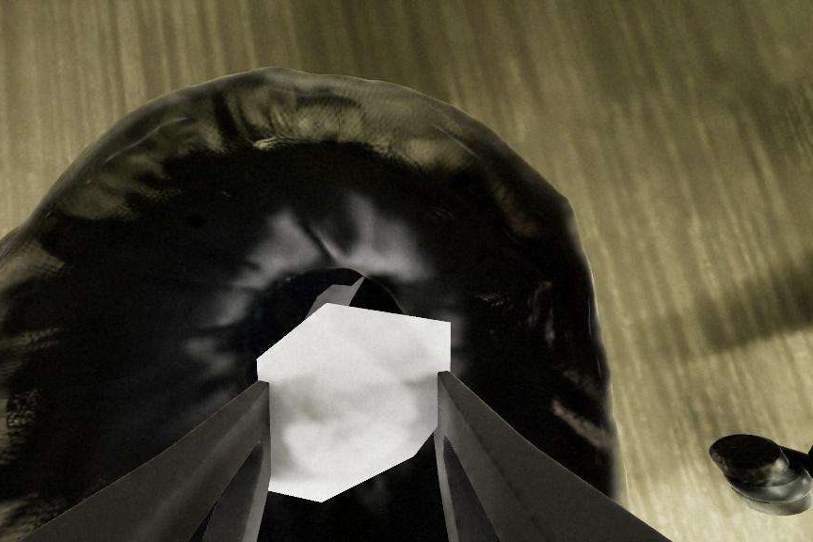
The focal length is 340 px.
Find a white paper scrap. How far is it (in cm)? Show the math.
Pixel: (329, 390)
Endpoints: (332, 496), (362, 308)
Size in the image = sqrt((362 - 332)^2 + (496 - 308)^2) = 190 px
True size: about 4.4 cm
Distance from the camera = focal length * true size / size in the image = 340 * 4.4 / 190 = 7.9 cm
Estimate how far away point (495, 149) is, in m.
0.13
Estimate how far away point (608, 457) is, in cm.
11.4
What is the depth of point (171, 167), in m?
0.13
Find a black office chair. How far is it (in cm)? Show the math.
Pixel: (750, 461)
Endpoints: (778, 515), (782, 446)
Size in the image = sqrt((782 - 778)^2 + (515 - 446)^2) = 69 px
True size: about 6.3 cm
Distance from the camera = focal length * true size / size in the image = 340 * 6.3 / 69 = 31.0 cm
